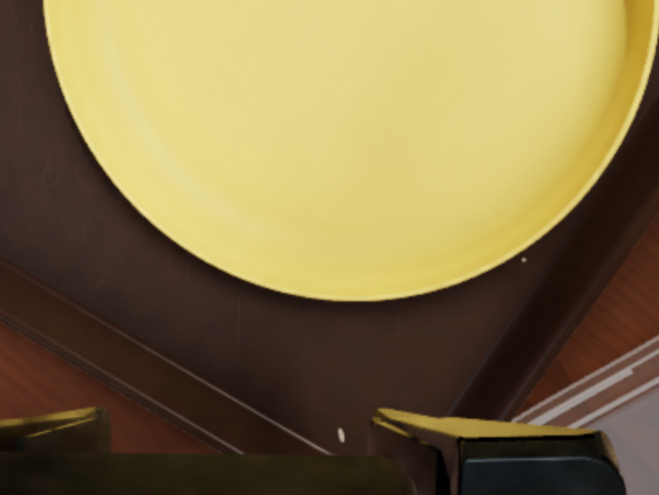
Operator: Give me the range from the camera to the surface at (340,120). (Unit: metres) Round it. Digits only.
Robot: 0.32
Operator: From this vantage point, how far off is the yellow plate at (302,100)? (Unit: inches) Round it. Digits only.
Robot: 13
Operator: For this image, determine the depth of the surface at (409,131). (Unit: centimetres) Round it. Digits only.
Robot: 32
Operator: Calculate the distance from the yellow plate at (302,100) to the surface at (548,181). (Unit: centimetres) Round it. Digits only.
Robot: 8
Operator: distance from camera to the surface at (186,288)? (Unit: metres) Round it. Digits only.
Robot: 0.36
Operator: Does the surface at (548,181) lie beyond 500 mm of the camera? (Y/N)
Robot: N
